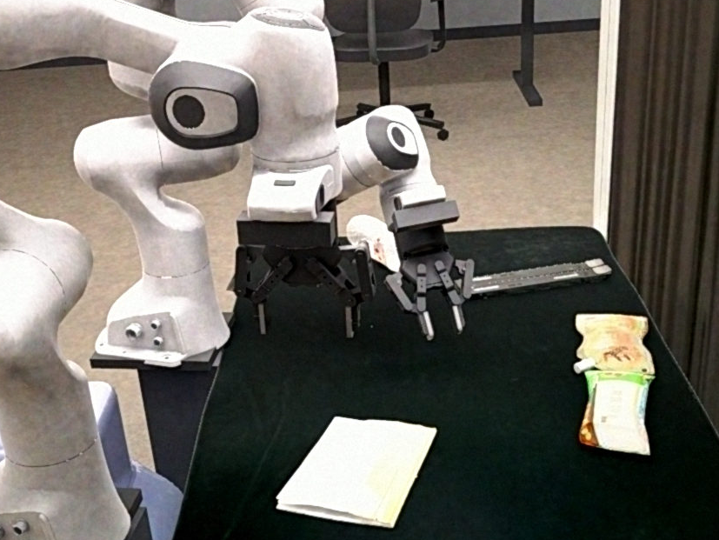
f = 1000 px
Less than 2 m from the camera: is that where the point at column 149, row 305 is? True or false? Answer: True.
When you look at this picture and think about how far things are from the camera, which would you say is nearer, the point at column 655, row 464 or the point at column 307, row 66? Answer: The point at column 307, row 66.
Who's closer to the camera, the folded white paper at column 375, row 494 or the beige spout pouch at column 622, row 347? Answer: The folded white paper.
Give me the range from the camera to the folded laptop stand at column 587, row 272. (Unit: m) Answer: 1.82 m.
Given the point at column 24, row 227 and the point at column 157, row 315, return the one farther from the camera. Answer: The point at column 157, row 315.
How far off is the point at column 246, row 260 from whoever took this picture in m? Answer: 1.04 m.
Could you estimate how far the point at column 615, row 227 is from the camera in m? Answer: 2.34 m.
